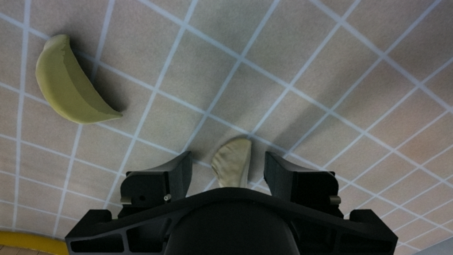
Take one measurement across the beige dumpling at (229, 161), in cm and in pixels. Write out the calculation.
Real size ≈ 3.3 cm
Edges: (211, 161), (249, 163)
Size in the image = √((249 − 211)² + (163 − 161)²) = 38 px
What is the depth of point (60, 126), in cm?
16.3
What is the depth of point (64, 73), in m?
0.121
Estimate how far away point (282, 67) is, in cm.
14.0
